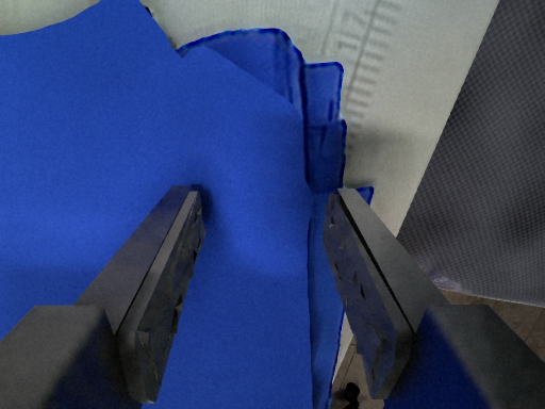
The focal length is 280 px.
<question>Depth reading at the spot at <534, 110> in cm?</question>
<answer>27.3 centimetres.</answer>
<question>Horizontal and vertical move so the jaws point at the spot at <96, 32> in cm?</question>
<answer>4.2 centimetres left, then 4.1 centimetres up.</answer>
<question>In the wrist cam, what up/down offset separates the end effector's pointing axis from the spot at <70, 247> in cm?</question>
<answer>1.4 centimetres down.</answer>
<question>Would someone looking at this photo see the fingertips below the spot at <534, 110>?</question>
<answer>Yes.</answer>
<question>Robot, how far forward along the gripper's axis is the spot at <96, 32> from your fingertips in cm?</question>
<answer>2.5 centimetres.</answer>
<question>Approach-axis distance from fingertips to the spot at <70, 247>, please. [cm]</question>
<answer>0.7 centimetres.</answer>
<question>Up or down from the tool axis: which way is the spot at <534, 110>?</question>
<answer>Down.</answer>
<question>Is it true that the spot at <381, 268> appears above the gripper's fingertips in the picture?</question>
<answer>No.</answer>
